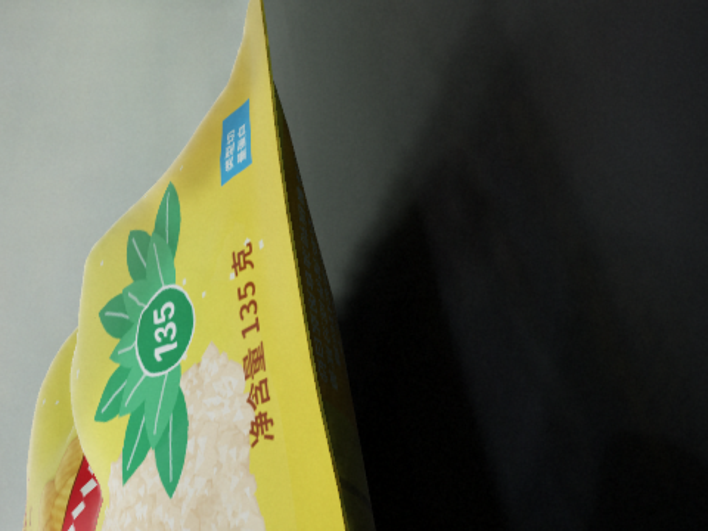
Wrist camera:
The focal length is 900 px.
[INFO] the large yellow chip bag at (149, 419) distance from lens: 181 mm
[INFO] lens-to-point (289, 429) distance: 156 mm
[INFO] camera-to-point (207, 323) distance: 179 mm
